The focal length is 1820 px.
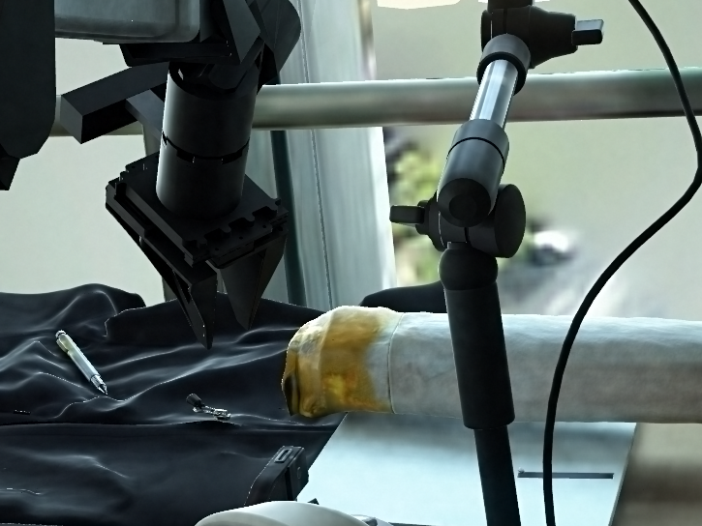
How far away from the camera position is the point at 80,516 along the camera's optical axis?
1.147 meters

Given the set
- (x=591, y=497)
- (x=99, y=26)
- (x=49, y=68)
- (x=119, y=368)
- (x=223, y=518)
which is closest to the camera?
(x=223, y=518)

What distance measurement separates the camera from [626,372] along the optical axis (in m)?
1.177

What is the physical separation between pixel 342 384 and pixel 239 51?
259 mm

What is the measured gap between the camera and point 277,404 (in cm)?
135.5

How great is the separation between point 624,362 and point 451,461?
12.8 centimetres

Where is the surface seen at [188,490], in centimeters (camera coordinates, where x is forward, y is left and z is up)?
(119.6, 10.7, -15.0)

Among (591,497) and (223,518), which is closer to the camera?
(223,518)

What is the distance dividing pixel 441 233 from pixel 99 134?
1.540 ft

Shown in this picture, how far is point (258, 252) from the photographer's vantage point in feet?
4.014

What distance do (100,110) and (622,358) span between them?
14.94 inches

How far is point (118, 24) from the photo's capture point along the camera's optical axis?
3.282 feet

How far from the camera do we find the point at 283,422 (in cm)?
129.7

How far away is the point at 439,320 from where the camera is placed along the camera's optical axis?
4.078ft

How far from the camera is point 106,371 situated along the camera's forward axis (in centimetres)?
143.6

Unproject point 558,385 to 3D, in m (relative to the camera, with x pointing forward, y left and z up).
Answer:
(0.838, -0.095, -0.056)

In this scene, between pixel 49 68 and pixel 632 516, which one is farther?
pixel 632 516
